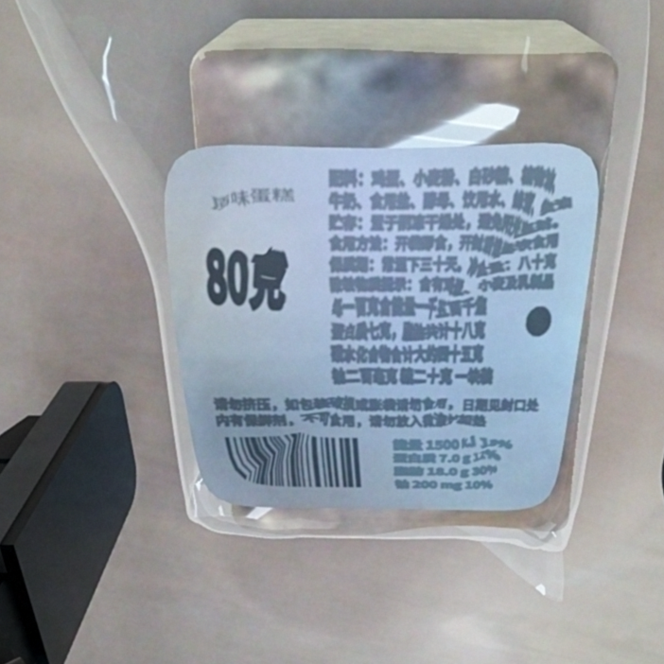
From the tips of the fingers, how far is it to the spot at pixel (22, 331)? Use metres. 0.105 m
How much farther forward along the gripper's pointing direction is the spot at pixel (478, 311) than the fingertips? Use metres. 0.006 m
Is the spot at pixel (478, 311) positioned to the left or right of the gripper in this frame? right
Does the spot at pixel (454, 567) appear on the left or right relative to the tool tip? right
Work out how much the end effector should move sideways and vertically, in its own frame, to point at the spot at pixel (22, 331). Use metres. left: 0.087 m, down: 0.015 m
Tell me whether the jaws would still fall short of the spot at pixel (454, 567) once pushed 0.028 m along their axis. yes
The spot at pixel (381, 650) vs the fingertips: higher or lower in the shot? lower
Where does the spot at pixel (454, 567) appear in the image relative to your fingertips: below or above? below
